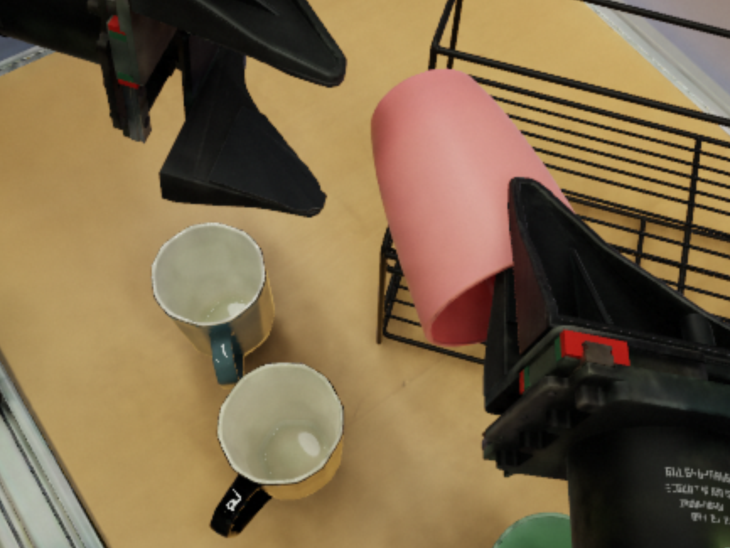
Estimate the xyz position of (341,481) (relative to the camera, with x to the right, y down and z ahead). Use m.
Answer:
(-0.018, 0.168, 0.578)

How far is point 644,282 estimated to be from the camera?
0.24m

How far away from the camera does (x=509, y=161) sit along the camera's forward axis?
275 mm

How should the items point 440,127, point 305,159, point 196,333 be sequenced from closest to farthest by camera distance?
1. point 440,127
2. point 196,333
3. point 305,159

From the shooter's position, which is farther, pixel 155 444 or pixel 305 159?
pixel 305 159

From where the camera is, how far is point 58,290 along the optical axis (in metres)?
0.65

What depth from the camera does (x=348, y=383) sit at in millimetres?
614

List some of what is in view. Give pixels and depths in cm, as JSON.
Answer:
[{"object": "red cup", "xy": [422, 122], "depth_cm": 29.0}, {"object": "teal cup", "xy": [193, 284], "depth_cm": 60.4}]

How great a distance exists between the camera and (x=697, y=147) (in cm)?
55.2

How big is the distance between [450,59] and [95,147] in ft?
1.20

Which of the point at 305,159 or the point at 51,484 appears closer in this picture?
the point at 51,484

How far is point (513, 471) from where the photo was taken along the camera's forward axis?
25.0cm

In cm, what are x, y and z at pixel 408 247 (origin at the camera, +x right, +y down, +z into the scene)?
(1.8, -1.1, 28.3)

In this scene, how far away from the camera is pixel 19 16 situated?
31.5 centimetres

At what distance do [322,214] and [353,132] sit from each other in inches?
4.01

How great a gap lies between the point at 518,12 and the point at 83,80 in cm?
47.7

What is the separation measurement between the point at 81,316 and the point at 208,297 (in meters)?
0.11

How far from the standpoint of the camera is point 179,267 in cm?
57.3
